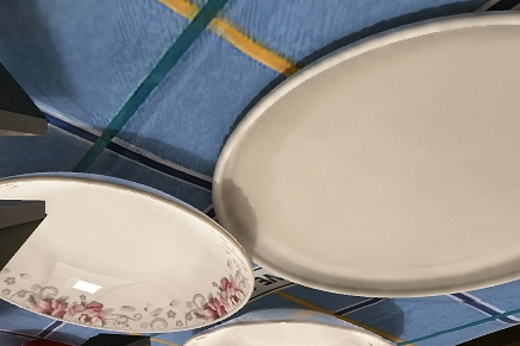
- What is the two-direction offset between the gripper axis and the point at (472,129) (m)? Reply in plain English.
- Move 0.182m to the right and 0.017m up.
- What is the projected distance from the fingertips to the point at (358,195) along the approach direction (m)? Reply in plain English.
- About 0.084m.
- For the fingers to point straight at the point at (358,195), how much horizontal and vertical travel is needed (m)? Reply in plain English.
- 0.142m to the right and 0.015m down should do it.
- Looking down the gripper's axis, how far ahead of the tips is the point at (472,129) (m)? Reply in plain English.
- 0.048m.
